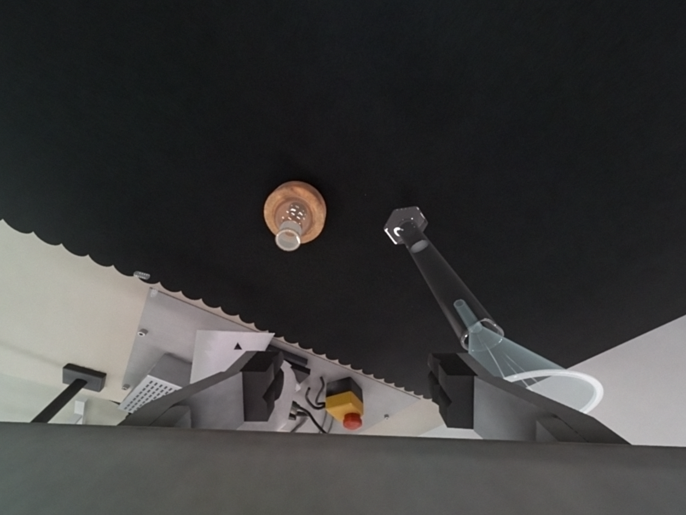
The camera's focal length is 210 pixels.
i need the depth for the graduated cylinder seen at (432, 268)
7.7 inches
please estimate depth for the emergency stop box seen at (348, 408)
18.7 inches
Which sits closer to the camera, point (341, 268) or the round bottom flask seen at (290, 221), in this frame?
The round bottom flask seen at (290, 221)
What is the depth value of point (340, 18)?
7.7 inches
